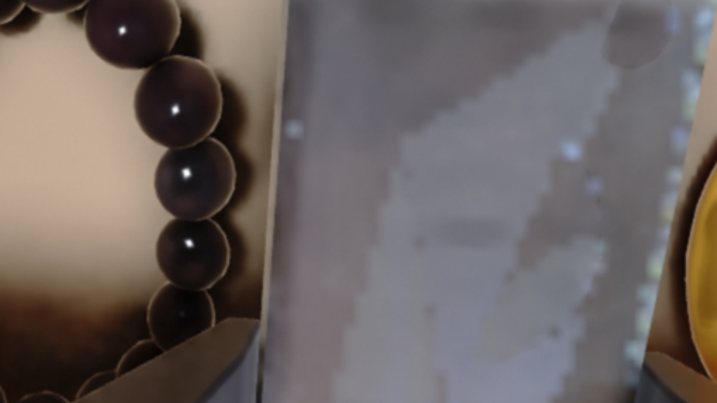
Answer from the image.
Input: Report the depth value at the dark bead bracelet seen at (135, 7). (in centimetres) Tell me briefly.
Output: Approximately 11.2 centimeters.
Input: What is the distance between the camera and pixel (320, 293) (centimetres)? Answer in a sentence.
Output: That's 9.5 centimeters.
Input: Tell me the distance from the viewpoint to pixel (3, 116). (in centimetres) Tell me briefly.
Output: Approximately 13.8 centimeters.
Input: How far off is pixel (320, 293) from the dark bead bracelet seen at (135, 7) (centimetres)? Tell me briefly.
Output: Somewhere around 4.5 centimeters.
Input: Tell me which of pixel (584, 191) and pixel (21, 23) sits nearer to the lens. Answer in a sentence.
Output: It looks like pixel (584, 191) is nearer.
